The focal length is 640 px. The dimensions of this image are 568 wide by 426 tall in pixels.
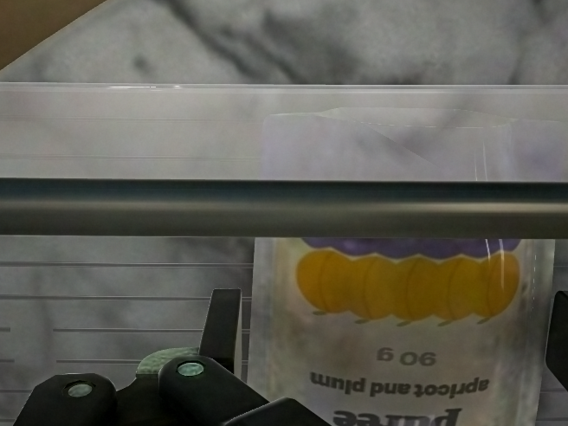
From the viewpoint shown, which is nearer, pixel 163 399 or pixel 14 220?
pixel 14 220

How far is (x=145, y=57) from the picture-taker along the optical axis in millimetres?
159

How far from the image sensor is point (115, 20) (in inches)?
6.15

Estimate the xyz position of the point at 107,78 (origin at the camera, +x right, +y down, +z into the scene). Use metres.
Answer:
(-0.044, -0.034, 0.160)

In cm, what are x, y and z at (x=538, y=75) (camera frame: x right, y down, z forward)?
(6.4, -3.5, 16.2)

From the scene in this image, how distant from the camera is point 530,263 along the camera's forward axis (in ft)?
0.51

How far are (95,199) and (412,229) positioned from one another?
0.064ft

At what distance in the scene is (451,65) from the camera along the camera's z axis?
16.1 cm

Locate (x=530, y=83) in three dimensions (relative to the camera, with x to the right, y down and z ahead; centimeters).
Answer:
(6.2, -3.3, 16.3)

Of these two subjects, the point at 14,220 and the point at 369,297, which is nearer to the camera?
the point at 14,220

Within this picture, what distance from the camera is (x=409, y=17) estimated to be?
158 mm

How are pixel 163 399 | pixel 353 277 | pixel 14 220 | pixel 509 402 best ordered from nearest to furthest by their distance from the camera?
1. pixel 14 220
2. pixel 163 399
3. pixel 353 277
4. pixel 509 402

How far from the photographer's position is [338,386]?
0.16m

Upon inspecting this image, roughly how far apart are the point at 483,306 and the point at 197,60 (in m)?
0.09

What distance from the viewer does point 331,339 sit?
0.15 metres

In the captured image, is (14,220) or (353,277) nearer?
(14,220)

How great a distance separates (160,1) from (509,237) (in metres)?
0.13

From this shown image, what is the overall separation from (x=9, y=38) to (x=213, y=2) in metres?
0.82

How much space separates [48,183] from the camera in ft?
0.13

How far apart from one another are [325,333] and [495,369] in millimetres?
44

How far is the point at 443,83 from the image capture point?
16.2 cm

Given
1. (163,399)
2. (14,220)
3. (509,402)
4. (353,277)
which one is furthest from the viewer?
(509,402)
